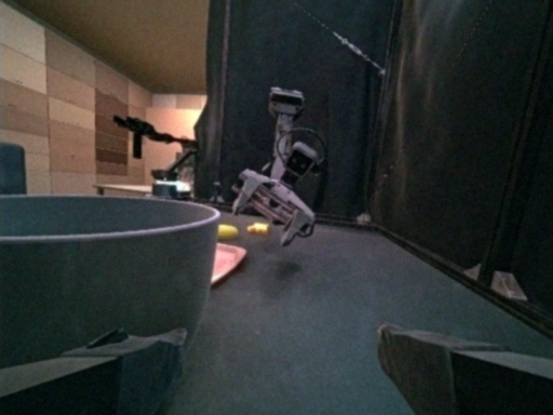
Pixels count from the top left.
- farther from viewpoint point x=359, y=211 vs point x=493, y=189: Point x=359, y=211
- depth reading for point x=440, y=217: 43.0 cm
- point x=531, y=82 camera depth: 24.7 cm
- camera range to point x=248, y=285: 23.9 cm
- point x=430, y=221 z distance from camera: 45.8 cm
